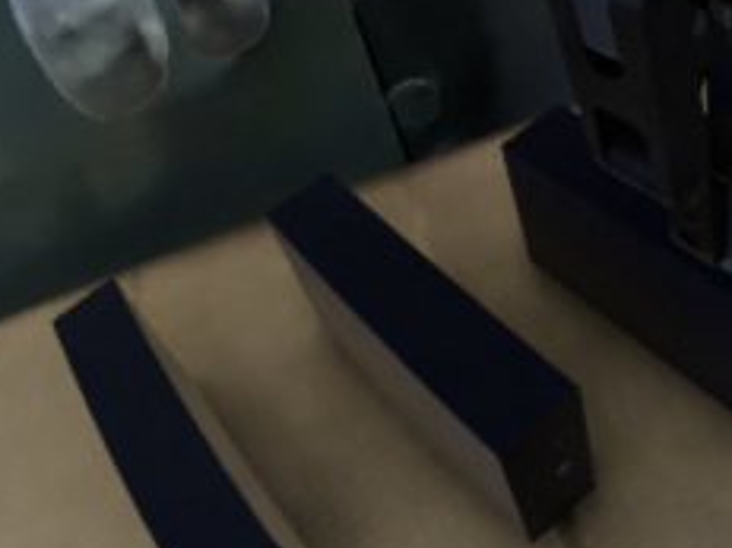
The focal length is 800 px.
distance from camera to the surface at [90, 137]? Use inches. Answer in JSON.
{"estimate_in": 16.6}

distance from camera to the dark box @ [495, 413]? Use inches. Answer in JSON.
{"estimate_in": 9.5}

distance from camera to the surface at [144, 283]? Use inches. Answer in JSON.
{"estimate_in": 17.7}

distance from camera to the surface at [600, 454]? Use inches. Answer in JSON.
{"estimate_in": 11.9}

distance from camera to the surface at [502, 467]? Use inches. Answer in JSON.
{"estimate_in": 9.3}

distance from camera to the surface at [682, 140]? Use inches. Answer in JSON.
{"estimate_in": 5.5}

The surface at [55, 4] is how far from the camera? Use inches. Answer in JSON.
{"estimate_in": 11.8}

